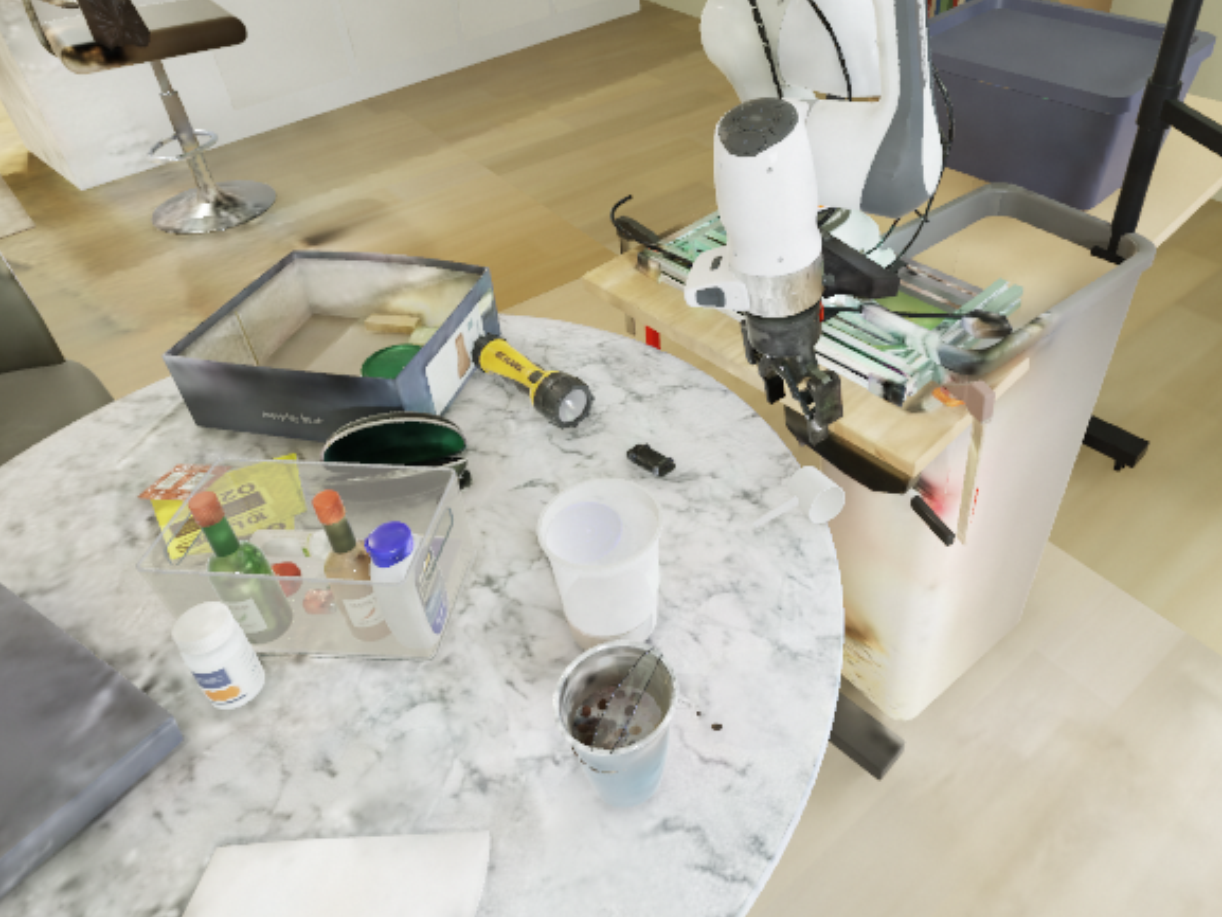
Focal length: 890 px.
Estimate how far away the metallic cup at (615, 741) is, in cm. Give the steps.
Physical size ≈ 13.8 cm
Edges: (615, 642), (615, 806)
Apparent size = 806 - 642 = 164 px
Distance from the camera = focal length × physical size / apparent size = 890 × 13.8 / 164 = 74.9 cm
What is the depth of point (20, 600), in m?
0.894
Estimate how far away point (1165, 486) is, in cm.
205.6
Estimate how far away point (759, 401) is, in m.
2.313
